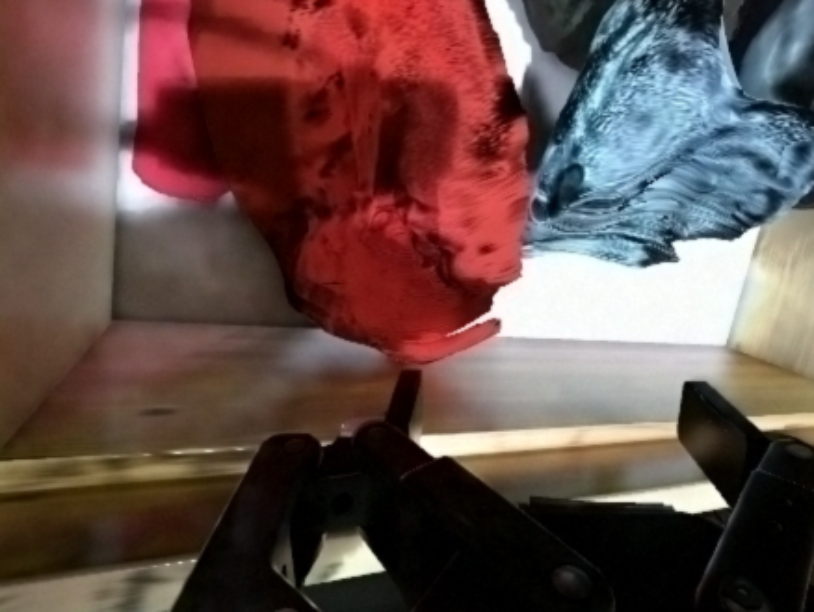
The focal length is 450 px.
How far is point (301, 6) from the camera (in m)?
0.22
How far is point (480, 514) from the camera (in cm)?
7.9
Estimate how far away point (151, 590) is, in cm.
13.4
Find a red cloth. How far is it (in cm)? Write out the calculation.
Location: (326, 36)
Edge pixels: (206, 120), (490, 19)
Size in pixels = √((490 - 206)² + (120 - 19)²) = 301 px
Actual size ≈ 15.8 cm
Depth = focal length × actual size / size in pixels = 450 × 15.8 / 301 = 23.6 cm
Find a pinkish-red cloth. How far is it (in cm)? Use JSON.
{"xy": [175, 127], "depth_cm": 25.3}
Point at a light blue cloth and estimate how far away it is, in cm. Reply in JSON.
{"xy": [675, 177], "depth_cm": 28.9}
